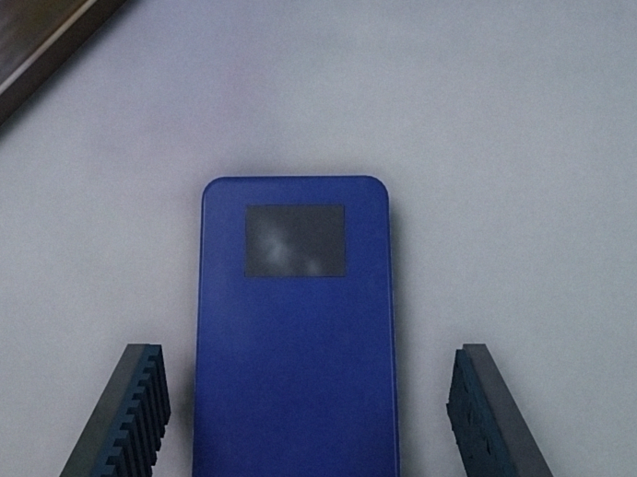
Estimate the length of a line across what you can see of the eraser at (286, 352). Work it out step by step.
True size ≈ 5.4 cm
Edge pixels: (196, 352), (395, 352)
Apparent size = 395 − 196 = 199 px
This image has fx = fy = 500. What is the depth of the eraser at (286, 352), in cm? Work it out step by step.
Depth = focal length × true size / apparent size = 500 × 5.4 / 199 = 13.6 cm
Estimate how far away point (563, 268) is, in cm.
16.3
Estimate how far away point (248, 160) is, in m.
0.171
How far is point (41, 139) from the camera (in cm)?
17.3
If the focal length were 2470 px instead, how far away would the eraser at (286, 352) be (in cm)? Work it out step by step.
Depth = focal length × true size / apparent size = 2470 × 5.4 / 199 = 67.0 cm
